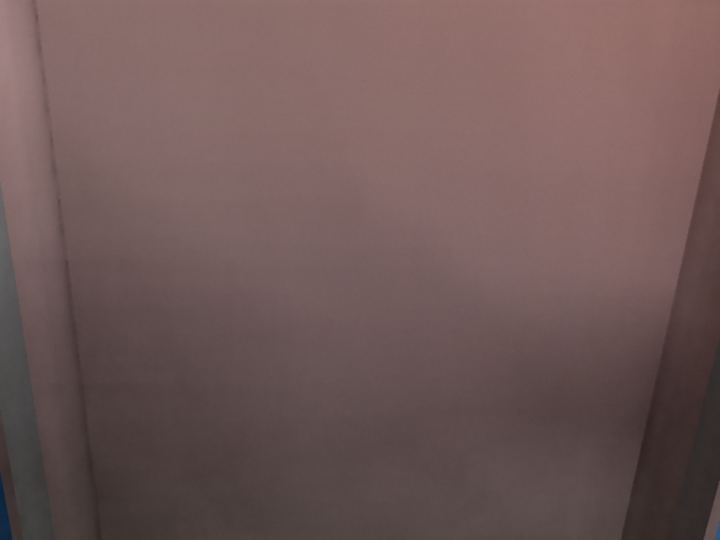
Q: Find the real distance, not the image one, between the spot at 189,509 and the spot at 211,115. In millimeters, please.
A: 44 millimetres
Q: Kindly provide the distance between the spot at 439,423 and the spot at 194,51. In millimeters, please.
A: 44 millimetres
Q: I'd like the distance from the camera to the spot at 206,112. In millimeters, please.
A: 63 millimetres
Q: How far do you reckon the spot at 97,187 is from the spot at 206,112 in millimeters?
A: 13 millimetres
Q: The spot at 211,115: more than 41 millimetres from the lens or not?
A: yes
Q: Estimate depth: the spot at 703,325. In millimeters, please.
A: 68 millimetres
